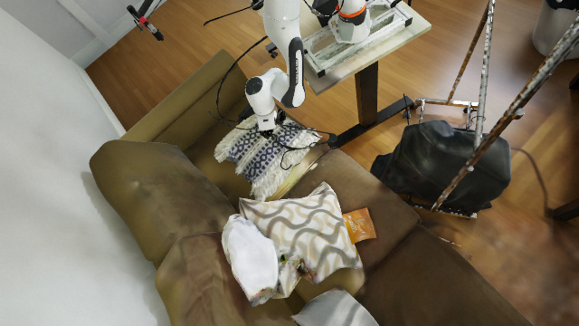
Does pixel (315, 158) lie farther from the camera than pixel (359, 321)?
yes
Looking at this photo, what's the depth of the wavy patterned pillow at pixel (314, 232)? No need to be exact.
112 centimeters
Could you work out the distance between the white cloth at pixel (257, 252) and the black coat hanger at pixel (332, 136)? No need to be exact.
64 centimeters
What is the depth value of the clothes rack at pixel (549, 68)? No need to be exact.
53 centimeters
